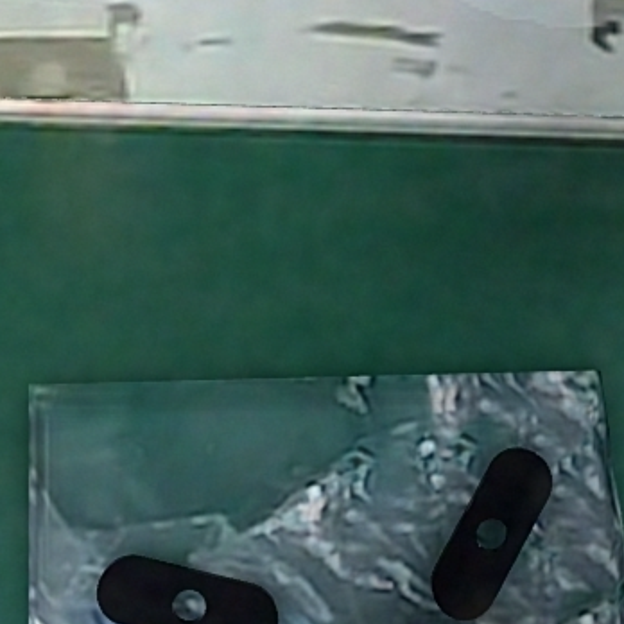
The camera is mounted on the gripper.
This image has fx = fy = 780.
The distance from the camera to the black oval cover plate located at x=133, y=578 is 193 millimetres.
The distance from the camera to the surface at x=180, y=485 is 194 millimetres.
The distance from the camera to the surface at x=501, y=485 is 196 millimetres.
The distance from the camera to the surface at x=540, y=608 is 204 millimetres.
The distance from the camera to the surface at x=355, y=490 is 197 millimetres.
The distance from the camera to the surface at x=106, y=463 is 192 millimetres.
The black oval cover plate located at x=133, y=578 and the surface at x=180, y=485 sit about 22 millimetres from each other.
